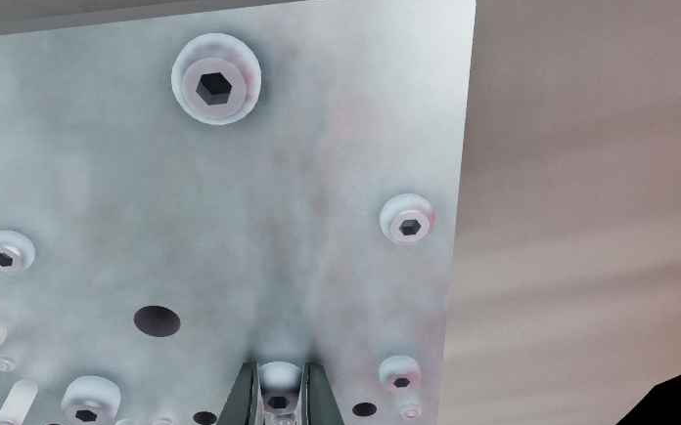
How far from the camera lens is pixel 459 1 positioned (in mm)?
67

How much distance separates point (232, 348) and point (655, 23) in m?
0.161

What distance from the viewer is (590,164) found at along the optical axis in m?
0.189

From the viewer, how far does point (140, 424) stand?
0.122m

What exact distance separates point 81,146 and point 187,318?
1.71 inches

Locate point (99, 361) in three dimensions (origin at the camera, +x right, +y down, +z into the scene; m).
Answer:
(-0.055, 0.034, 0.107)

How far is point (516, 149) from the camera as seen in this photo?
7.08 inches

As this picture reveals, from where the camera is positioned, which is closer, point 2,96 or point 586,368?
point 2,96

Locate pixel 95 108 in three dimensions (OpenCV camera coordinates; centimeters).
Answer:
(-3.9, -1.6, 7.1)

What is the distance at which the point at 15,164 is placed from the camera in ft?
0.247

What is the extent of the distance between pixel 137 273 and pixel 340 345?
4.7 centimetres

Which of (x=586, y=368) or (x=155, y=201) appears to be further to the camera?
(x=586, y=368)

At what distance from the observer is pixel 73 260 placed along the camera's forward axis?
88 mm

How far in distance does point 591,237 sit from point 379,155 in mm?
163

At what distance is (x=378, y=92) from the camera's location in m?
0.074

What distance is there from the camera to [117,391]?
0.110 meters

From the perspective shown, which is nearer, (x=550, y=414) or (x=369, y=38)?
(x=369, y=38)
